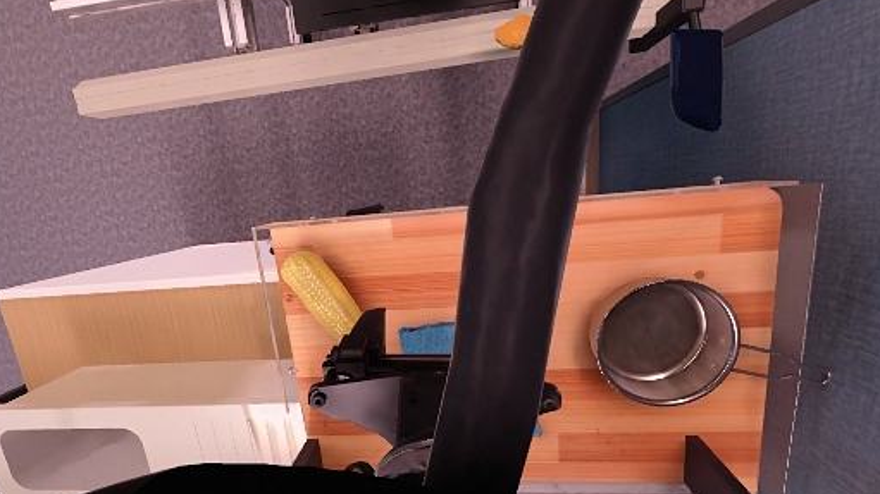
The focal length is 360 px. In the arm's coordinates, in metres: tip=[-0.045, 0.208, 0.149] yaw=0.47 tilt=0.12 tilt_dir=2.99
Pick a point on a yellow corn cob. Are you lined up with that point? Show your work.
Yellow corn cob: at (305, 276)
Where the gripper would land: (439, 283)
Offset right in the picture ≈ -0.102 m
Offset up in the picture ≈ 0.011 m
Picture right, in the arm's axes = (cos(yaw), sin(yaw)) = (cos(0.47), sin(0.47)) = (0.892, 0.453)
Picture up, in the arm's axes = (-sin(yaw), cos(yaw)) = (-0.453, 0.892)
Move = offset right × picture right + offset up × picture up = -0.102 × (0.892, 0.453) + 0.011 × (-0.453, 0.892) = (-0.096, -0.036) m
Goal = tip + move = (-0.045, 0.208) + (-0.096, -0.036) = (-0.141, 0.172) m
Length of the move = √((-0.096)² + (-0.036)²) = 0.103 m
Lined up (within 0.02 m)? 0.103 ≥ 0.02, so no
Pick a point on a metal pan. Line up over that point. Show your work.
Metal pan: at (632, 341)
Where the gripper would land: (439, 283)
Offset right in the picture ≈ 0.157 m
Offset up in the picture ≈ -0.045 m
Picture right, in the arm's axes = (cos(yaw), sin(yaw)) = (cos(0.47), sin(0.47)) = (0.892, 0.453)
Picture up, in the arm's axes = (-sin(yaw), cos(yaw)) = (-0.453, 0.892)
Move = offset right × picture right + offset up × picture up = 0.157 × (0.892, 0.453) + (-0.045) × (-0.453, 0.892) = (0.160, 0.031) m
Goal = tip + move = (-0.045, 0.208) + (0.160, 0.031) = (0.115, 0.239) m
Length of the move = √(0.160² + 0.031²) = 0.163 m
Lined up to begin with (within 0.02 m)? 0.163 ≥ 0.02, so no
